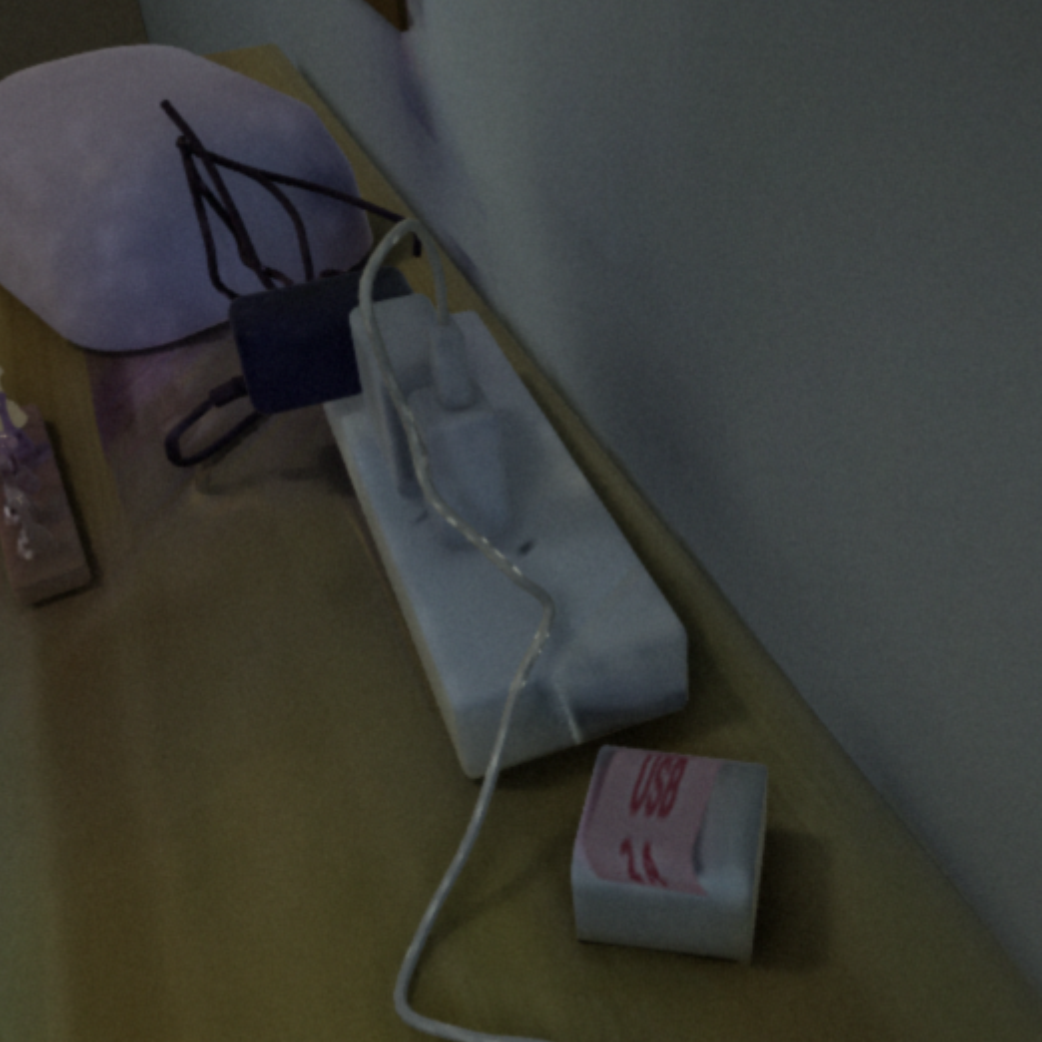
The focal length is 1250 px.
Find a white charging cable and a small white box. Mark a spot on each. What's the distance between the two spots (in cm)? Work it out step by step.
White charging cable: at (372, 266), depth ~ 28.8 cm
Small white box: at (639, 891), depth ~ 27.2 cm
Offset across the image ~ 15.1 cm
Depth offset = 28.8 - 27.2 = 1.6 cm
Straight-line distance = sqrt(offset across the image**2 + depth offset**2) = sqrt(15.1**2 + 1.6**2) = 15.2 cm
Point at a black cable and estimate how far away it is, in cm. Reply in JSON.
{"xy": [226, 200], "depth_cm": 47.6}
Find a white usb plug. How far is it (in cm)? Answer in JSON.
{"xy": [450, 362], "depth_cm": 33.3}
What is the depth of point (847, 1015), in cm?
27.0
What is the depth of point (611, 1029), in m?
0.27
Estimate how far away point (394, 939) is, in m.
0.29
